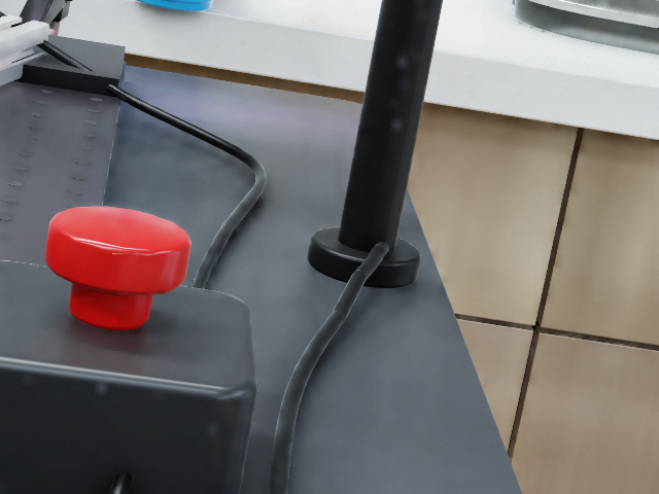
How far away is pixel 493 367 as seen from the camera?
1.418m

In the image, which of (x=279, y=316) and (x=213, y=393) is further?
(x=279, y=316)

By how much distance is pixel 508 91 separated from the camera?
4.344 feet

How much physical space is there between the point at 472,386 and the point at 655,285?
2.379ft

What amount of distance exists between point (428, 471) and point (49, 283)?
0.136m

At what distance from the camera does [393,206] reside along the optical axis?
0.798 m

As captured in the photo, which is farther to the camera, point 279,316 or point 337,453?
point 279,316

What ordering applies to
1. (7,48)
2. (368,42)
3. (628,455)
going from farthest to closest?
(628,455), (368,42), (7,48)

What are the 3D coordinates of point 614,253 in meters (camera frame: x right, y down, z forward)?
(0.208, 0.005, 1.393)

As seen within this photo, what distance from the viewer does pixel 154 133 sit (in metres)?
0.983

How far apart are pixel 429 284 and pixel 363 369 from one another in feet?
0.405

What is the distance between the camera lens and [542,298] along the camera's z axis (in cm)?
141.7

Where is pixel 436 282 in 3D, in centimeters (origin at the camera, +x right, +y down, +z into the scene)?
(4.6, 1.5, 81.9)

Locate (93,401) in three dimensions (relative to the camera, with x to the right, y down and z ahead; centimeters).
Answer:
(-6.5, 4.3, 52.7)

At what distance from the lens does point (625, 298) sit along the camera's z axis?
1.404 metres

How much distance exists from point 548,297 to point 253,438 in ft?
2.645

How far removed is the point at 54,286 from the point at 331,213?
0.320 m

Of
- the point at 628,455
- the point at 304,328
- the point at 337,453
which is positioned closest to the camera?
the point at 337,453

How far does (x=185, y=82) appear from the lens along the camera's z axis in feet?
3.646

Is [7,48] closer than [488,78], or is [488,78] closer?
[7,48]

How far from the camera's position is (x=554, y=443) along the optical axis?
1434 millimetres

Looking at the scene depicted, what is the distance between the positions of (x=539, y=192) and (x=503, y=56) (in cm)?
10.9

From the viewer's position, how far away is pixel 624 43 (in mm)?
1448
